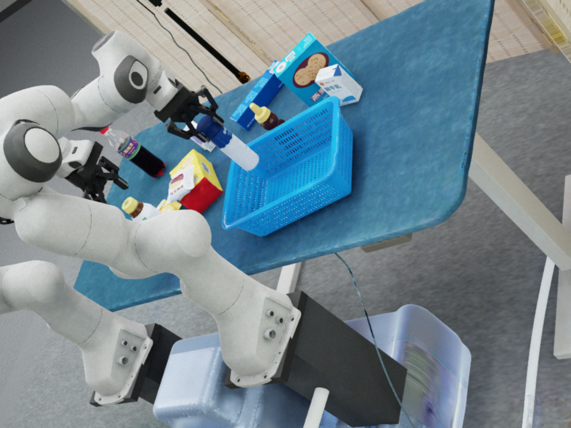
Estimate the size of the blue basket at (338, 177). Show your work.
Real span ≈ 34.8 cm
Opposite edges: (224, 202), (352, 138)
Span in the image = √((352 - 224)² + (202 - 138)²) = 143 px
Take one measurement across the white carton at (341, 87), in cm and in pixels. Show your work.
Real span ≈ 12.0 cm
Opposite edges: (321, 68), (356, 101)
Span in the image = √((356 - 321)² + (101 - 68)²) = 48 px
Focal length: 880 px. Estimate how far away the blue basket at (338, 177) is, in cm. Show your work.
Distance = focal length × real span / span in the image = 880 × 34.8 / 143 = 214.2 cm
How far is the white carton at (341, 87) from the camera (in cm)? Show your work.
Distance = focal length × real span / span in the image = 880 × 12.0 / 48 = 220.0 cm
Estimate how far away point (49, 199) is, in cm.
154.2
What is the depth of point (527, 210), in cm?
222.4
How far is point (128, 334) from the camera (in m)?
2.181
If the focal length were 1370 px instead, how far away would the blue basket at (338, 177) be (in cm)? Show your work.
Distance = focal length × real span / span in the image = 1370 × 34.8 / 143 = 333.4 cm
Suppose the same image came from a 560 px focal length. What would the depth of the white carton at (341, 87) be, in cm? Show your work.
Distance = focal length × real span / span in the image = 560 × 12.0 / 48 = 140.0 cm
